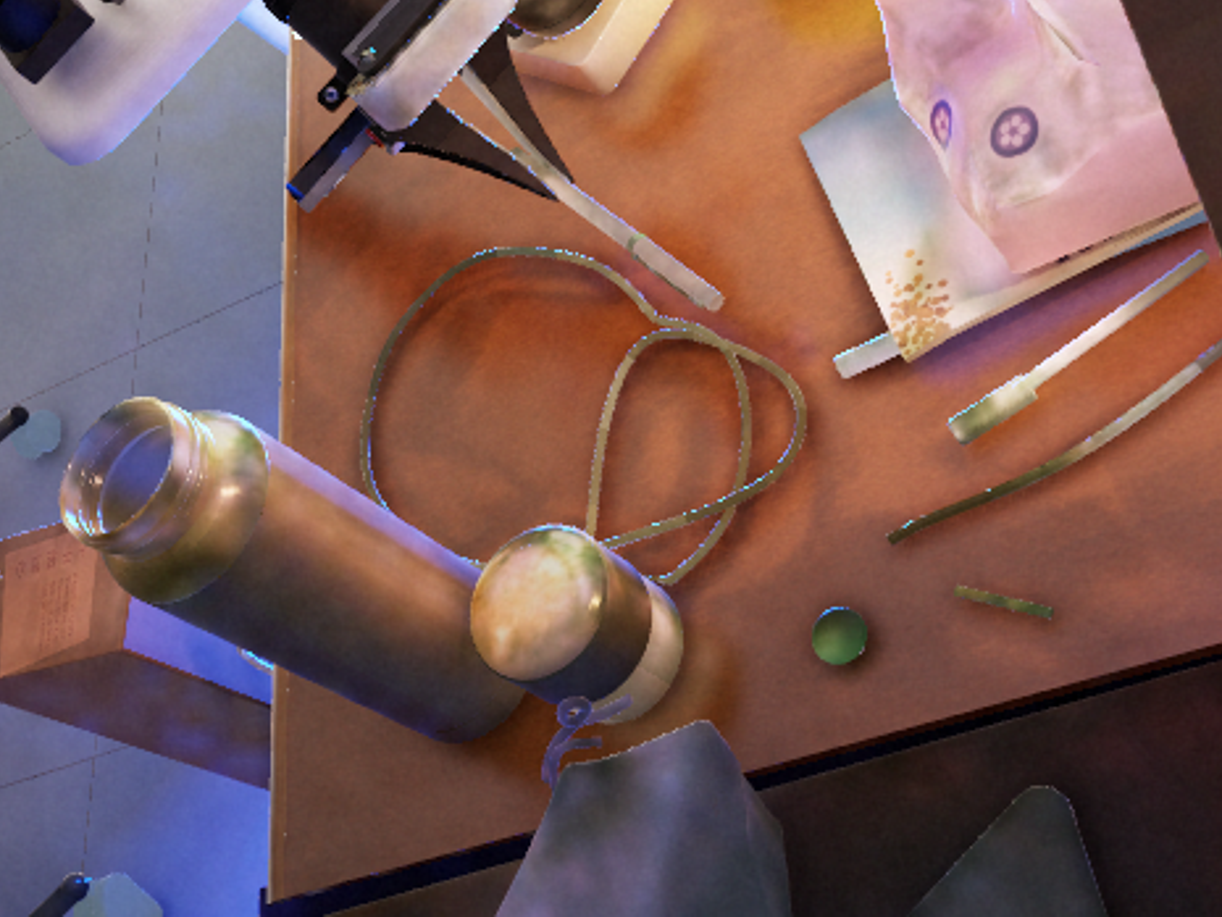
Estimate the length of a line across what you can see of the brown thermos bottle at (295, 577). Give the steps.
Actual span ~ 6.9 cm
Edge pixels: (258, 656), (341, 482)
Apparent span = sqrt((341 - 258)**2 + (656 - 482)**2) = 193 px
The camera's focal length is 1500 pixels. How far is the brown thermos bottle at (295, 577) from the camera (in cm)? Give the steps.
Distance = focal length * actual span / apparent span = 1500 * 6.9 / 193 = 53.6 cm
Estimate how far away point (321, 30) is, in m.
0.666
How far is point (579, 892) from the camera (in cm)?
47.5
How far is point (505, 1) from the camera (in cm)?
60.1
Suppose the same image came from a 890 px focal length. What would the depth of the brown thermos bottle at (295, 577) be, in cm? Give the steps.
Distance = focal length * actual span / apparent span = 890 * 6.9 / 193 = 31.8 cm
